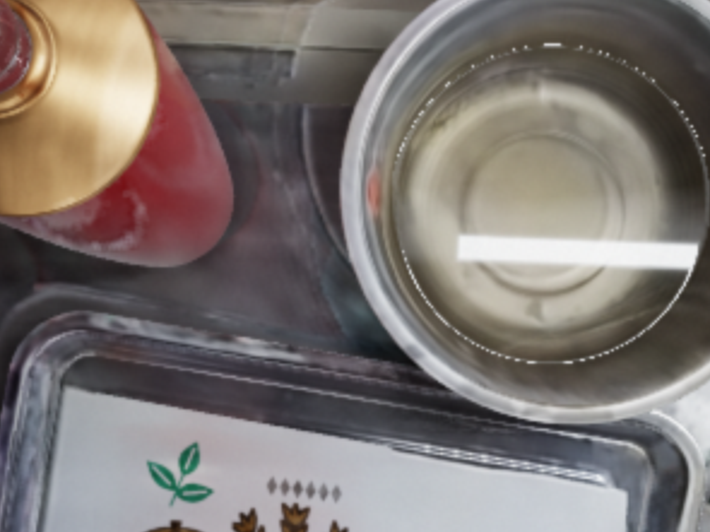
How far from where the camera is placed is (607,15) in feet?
1.16

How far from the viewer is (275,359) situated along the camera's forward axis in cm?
35.1

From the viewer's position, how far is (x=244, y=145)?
15.08 inches

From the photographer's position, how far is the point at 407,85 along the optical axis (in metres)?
0.35

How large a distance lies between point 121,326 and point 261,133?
4.75 inches

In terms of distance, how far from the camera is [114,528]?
1.168 ft

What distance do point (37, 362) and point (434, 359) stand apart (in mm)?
194

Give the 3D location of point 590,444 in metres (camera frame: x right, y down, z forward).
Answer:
(0.121, 0.092, 0.364)

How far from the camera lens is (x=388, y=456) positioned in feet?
1.19

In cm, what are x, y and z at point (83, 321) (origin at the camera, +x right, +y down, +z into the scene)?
(-13.2, 2.8, 35.2)

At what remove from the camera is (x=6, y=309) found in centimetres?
37.2

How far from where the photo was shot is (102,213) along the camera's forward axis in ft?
0.73

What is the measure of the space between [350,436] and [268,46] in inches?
8.52

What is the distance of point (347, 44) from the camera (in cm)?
41.1

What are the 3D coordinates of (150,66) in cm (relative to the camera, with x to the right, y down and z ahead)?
(-5.7, -5.4, 21.0)
